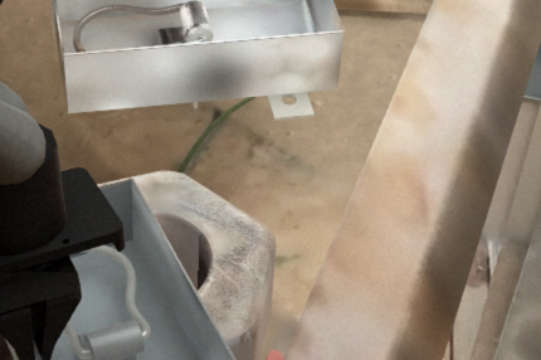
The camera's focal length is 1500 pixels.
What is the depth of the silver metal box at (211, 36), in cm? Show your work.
Real size ≈ 19.9 cm
Edges: (56, 50), (343, 26)
Apparent size = √((343 - 56)² + (50 - 26)²) = 288 px
Depth = focal length × real size / apparent size = 1500 × 19.9 / 288 = 103.6 cm
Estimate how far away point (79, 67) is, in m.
0.979
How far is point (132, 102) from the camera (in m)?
1.005
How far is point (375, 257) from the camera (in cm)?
52.4
